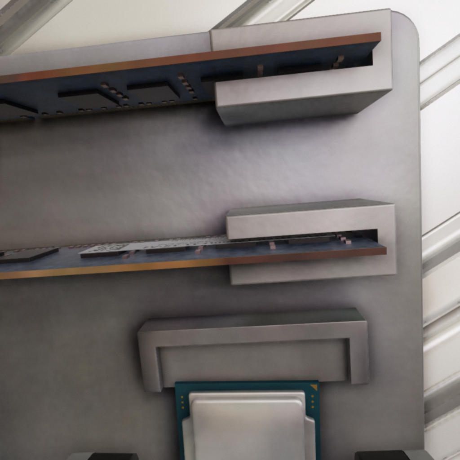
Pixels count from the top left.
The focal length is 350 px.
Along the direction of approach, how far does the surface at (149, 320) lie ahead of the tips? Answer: 0.5 inches.
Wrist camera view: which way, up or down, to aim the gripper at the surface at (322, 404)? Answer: Up.
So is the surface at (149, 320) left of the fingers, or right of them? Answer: Left.
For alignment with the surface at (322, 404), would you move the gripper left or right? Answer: Right.
